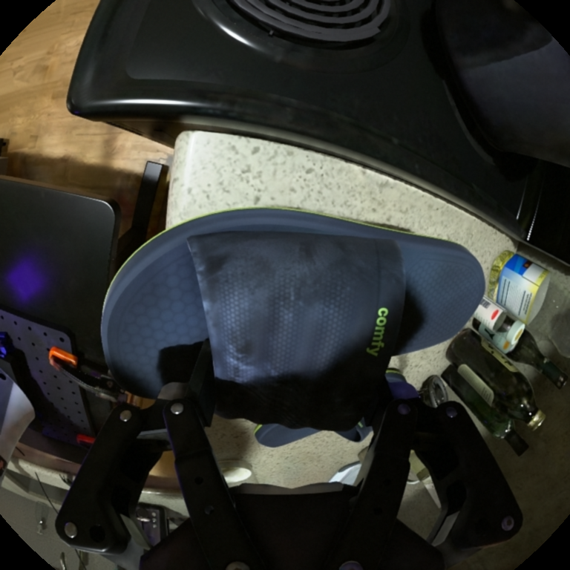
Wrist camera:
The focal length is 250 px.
- What is the distance between the camera and pixel x=514, y=442? I need it in centimetres. Round it. Just the number.
= 27
- Is the navy slipper near x=268, y=286 further away from the camera than the small jar near x=500, y=319? True or false?
= false
- Which is further off, pixel x=183, y=254 or the olive oil bottle near x=519, y=397?
= olive oil bottle near x=519, y=397
- Range to pixel x=448, y=251? I need it in centimetres. Round it. Just the number.
= 14
- Compute the depth of pixel x=551, y=358 in camera coordinates. I need it in centimetres. Round it. Just the number.
= 27
- What is the distance between the camera and pixel x=418, y=193? I need it in centimetres. Round it. Just the number.
= 25
- I'd like the distance from the camera to pixel x=530, y=369. I need it in centimetres. Round it. Just the number.
= 31
